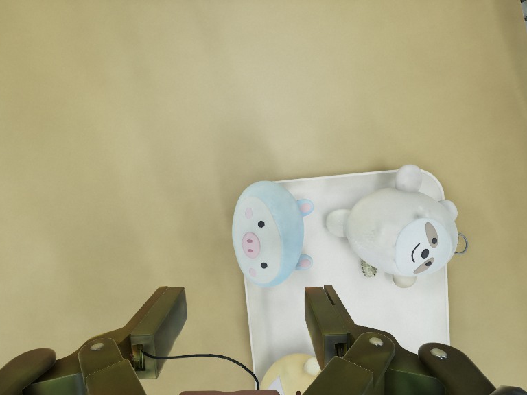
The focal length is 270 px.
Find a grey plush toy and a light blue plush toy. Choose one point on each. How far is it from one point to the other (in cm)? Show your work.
Grey plush toy: at (429, 239), depth ≈ 22.1 cm
Light blue plush toy: at (265, 254), depth ≈ 24.2 cm
Gap in the image plane ≈ 13.5 cm
Depth gap = 24.2 − 22.1 = 2.1 cm
Total distance = √(gap in the image plane² + depth gap²) = √(13.5² + 2.1²) = 13.7 cm
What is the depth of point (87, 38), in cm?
30.3
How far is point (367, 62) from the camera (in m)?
0.29
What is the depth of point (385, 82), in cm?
29.2
